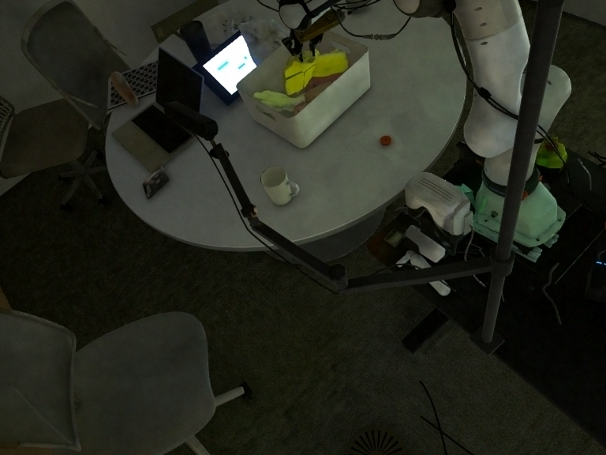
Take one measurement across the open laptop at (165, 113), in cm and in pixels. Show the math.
Actual size ≈ 38.6 cm
Edges: (139, 162), (191, 68)
Size in the image = √((191 − 139)² + (162 − 68)²) = 107 px
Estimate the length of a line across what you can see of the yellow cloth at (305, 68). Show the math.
Actual size ≈ 21.2 cm
Edges: (282, 80), (340, 51)
Size in the image = √((340 − 282)² + (80 − 51)²) = 65 px
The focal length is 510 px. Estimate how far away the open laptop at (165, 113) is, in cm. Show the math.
Depth = focal length × actual size ÷ size in the image = 510 × 38.6 ÷ 107 = 184.0 cm
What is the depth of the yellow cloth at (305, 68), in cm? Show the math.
Depth = focal length × actual size ÷ size in the image = 510 × 21.2 ÷ 65 = 166.3 cm
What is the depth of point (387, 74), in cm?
180.9
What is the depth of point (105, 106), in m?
2.50
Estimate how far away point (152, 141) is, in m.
1.88
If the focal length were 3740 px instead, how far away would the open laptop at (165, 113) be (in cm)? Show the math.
Depth = focal length × actual size ÷ size in the image = 3740 × 38.6 ÷ 107 = 1349.2 cm
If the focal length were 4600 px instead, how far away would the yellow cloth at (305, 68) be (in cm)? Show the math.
Depth = focal length × actual size ÷ size in the image = 4600 × 21.2 ÷ 65 = 1500.3 cm
